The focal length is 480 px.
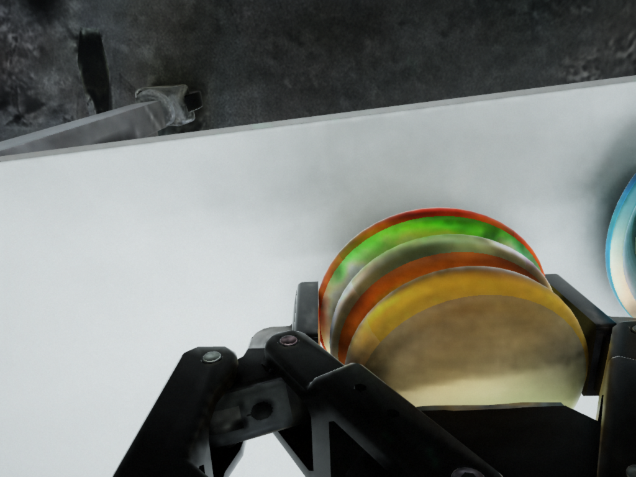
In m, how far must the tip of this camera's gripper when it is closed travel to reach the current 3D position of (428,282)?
0.054

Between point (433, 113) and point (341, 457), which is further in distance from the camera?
point (433, 113)

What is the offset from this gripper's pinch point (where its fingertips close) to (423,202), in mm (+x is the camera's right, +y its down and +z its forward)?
(3, -34, 13)

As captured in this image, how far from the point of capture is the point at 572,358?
12.1cm

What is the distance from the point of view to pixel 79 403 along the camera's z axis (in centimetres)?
22.3

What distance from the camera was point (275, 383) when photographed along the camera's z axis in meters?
0.115

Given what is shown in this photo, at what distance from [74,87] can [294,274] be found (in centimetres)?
91.6

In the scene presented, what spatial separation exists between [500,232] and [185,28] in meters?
0.888

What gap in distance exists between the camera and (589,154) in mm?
177

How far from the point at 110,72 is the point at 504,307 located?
97.3 cm

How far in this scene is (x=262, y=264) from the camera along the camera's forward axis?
195mm

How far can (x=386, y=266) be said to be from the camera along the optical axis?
133 millimetres

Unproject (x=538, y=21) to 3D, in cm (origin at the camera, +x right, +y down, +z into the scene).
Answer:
(40.0, -39.3, 87.7)

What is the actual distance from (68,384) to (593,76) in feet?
3.311

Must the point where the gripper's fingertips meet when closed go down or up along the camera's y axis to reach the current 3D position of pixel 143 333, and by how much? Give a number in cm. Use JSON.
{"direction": "down", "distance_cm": 2.1}

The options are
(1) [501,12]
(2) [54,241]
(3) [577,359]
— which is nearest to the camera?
(3) [577,359]

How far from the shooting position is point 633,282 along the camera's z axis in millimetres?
184

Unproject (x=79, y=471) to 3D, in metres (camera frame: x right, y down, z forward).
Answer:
(-0.118, 0.115, 0.240)

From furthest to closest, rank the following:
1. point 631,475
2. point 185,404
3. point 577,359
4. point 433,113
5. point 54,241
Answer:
point 54,241
point 433,113
point 577,359
point 185,404
point 631,475

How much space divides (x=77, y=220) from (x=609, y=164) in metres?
0.202

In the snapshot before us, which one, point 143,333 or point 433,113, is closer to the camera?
point 433,113

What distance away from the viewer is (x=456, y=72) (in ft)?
2.994

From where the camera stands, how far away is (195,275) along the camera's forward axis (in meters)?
0.197

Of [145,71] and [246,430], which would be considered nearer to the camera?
[246,430]

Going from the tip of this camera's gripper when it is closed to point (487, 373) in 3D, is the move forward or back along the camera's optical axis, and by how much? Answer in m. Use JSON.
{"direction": "back", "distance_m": 0.051}

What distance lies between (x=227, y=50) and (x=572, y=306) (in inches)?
34.74

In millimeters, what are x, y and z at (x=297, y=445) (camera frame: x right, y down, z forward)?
(-5, 50, 116)
